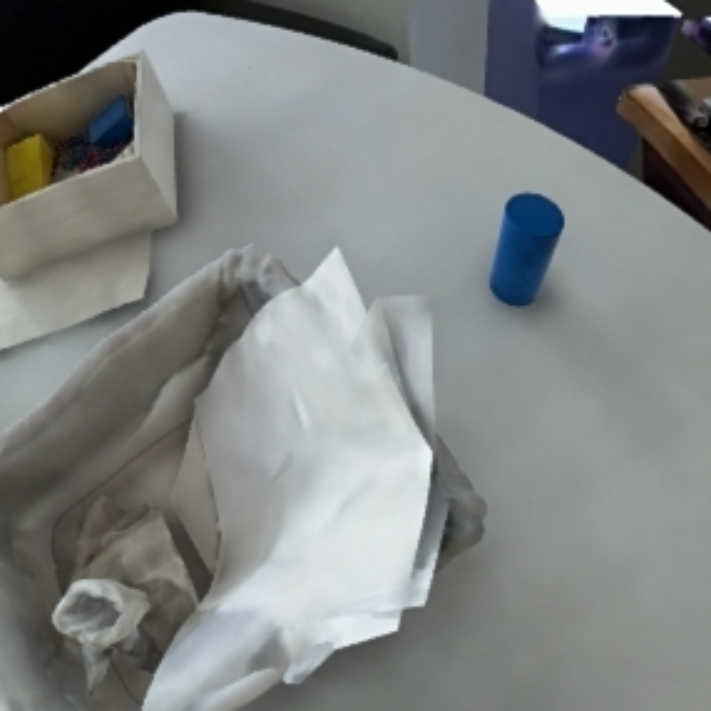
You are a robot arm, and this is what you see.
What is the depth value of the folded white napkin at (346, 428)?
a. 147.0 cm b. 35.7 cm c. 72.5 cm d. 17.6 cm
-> d. 17.6 cm
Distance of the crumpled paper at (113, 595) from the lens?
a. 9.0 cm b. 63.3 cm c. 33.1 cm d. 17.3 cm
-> d. 17.3 cm
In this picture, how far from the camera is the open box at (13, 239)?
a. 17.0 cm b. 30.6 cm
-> b. 30.6 cm
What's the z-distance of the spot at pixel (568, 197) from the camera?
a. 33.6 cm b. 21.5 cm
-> a. 33.6 cm
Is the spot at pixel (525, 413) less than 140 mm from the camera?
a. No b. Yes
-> a. No
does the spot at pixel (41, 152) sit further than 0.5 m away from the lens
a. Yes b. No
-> b. No
